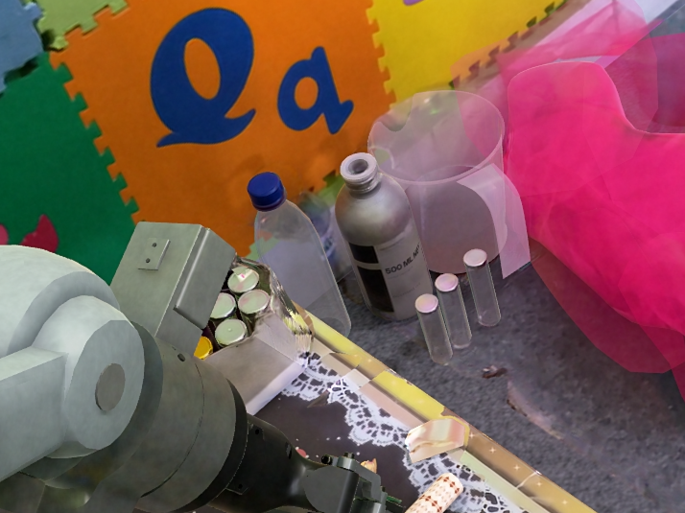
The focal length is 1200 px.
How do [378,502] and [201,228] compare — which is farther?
[378,502]

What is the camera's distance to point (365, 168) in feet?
3.67

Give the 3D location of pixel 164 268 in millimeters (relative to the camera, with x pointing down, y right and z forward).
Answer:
(6, -80, 539)

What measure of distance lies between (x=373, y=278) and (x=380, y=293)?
24 millimetres

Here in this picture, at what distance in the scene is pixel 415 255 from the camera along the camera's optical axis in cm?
117.2

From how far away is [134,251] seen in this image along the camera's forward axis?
55.5cm

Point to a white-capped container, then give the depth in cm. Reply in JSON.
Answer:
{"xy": [248, 284], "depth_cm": 81.9}

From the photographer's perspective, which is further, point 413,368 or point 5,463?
point 413,368

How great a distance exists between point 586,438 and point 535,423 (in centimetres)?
4.9

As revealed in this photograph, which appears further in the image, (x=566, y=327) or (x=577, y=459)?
(x=566, y=327)

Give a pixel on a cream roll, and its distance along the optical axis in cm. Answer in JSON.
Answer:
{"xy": [430, 501], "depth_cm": 74.2}

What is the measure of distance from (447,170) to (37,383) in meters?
0.89

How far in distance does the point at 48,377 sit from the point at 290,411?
16.89 inches

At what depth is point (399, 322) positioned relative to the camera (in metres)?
1.22

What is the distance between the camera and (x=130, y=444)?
500mm

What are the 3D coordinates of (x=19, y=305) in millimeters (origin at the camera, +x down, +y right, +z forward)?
(18, -120, 444)

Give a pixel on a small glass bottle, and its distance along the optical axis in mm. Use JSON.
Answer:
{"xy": [470, 260], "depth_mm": 1130}

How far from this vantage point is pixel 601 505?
1.03 m

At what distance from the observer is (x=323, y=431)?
0.83 metres

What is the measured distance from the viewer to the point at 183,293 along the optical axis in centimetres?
53.4

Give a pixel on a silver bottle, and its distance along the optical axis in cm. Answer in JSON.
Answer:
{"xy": [367, 197], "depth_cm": 111.5}
